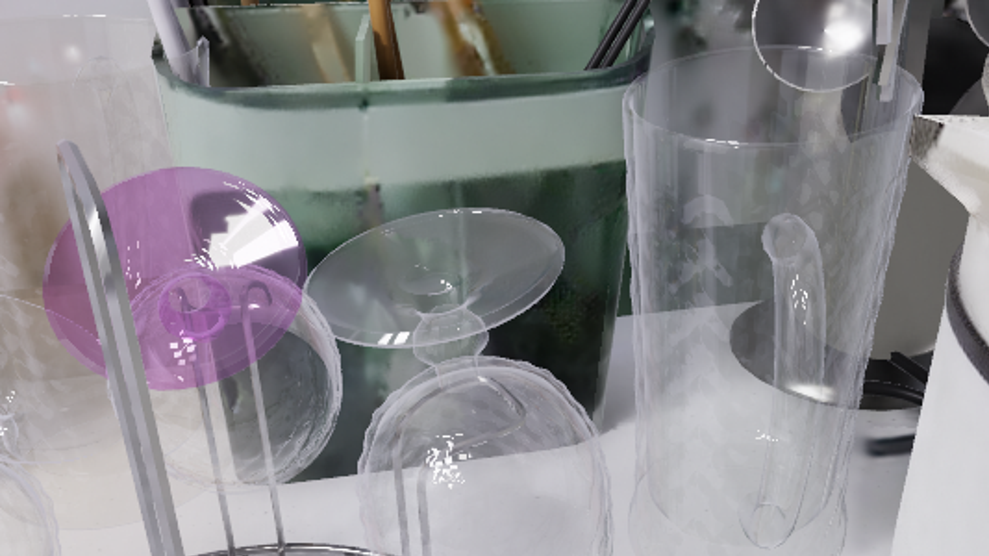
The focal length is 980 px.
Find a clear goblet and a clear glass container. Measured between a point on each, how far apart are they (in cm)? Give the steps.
Clear goblet: at (456, 443), depth ≈ 20.1 cm
Clear glass container: at (771, 243), depth ≈ 22.2 cm
Difference in the image plane ≈ 8.1 cm
Depth difference = 22.2 - 20.1 = 2.1 cm
Straight-line distance = sqrt(difference in the image plane^2 + depth difference^2) = sqrt(8.1^2 + 2.1^2) = 8.4 cm
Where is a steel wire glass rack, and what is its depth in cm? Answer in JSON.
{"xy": [147, 453], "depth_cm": 15.6}
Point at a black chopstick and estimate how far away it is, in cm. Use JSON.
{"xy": [619, 47], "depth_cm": 31.4}
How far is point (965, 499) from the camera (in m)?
0.173
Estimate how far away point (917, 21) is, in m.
0.312
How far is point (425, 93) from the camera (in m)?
0.278
